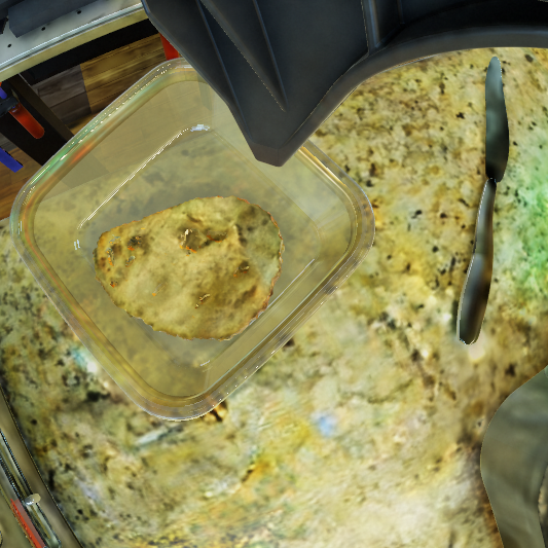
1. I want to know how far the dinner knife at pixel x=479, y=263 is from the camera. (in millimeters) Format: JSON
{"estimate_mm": 263}
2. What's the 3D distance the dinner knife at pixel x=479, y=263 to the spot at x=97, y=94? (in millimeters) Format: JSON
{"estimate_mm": 1375}
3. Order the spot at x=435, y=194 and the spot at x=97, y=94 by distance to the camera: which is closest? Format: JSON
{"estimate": "spot at x=435, y=194"}
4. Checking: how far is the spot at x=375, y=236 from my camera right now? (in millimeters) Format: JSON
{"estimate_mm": 273}
